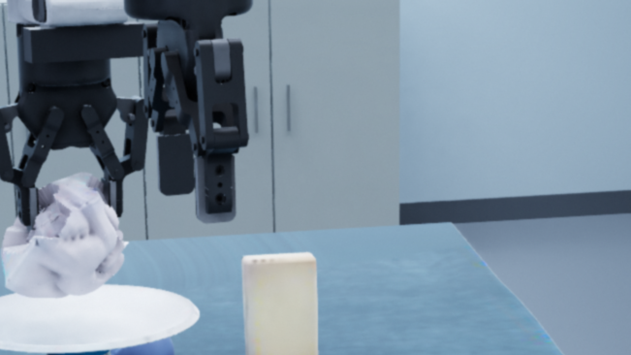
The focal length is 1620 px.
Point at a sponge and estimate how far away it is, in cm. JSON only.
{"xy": [282, 277], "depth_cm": 152.6}
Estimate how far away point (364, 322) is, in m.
1.697
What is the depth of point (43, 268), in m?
1.314
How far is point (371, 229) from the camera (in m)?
2.132
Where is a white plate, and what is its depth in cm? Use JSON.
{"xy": [6, 315], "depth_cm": 141.3}
